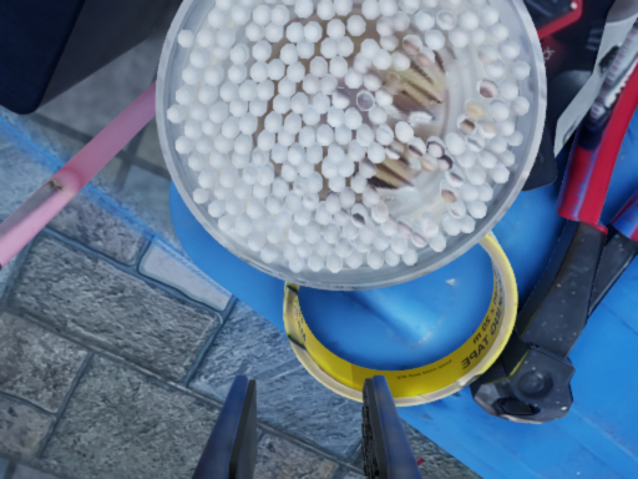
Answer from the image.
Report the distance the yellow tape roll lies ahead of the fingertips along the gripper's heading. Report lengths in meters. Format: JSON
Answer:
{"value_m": 0.057}
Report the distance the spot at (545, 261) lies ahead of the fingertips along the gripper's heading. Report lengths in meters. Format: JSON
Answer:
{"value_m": 0.067}
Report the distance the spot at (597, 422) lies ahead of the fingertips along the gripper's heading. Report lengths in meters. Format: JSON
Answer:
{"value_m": 0.083}
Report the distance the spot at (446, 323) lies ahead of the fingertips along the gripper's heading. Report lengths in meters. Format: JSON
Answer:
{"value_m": 0.073}
